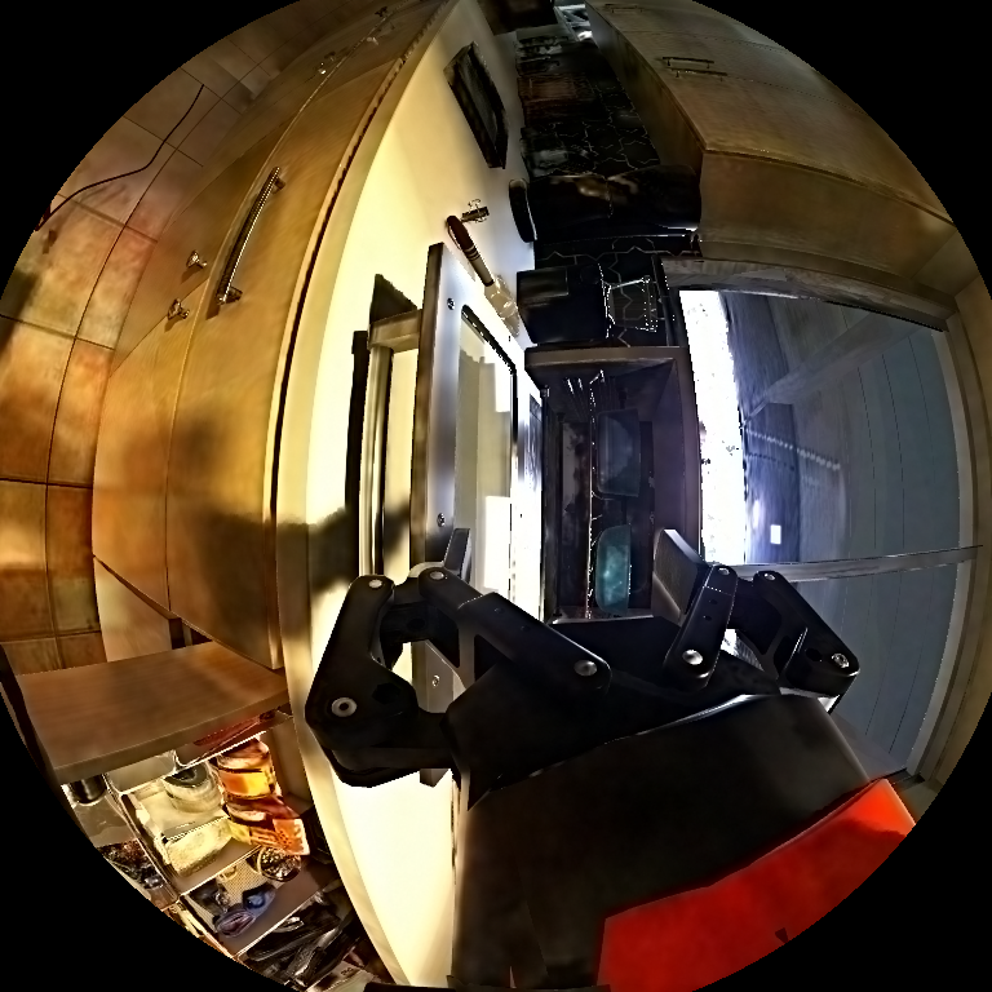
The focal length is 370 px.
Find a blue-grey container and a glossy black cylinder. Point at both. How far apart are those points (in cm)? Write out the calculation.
Blue-grey container: at (616, 456), depth ~ 38.1 cm
Glossy black cylinder: at (672, 187), depth ~ 51.0 cm
Difference in the image plane ~ 64.2 cm
Depth difference = 51.0 - 38.1 = 12.9 cm
Straight-line distance = sqrt(difference in the image plane**2 + depth difference**2) = sqrt(64.2**2 + 12.9**2) = 65.5 cm
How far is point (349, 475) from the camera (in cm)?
23.1
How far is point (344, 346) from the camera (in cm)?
21.9
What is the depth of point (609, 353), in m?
0.35
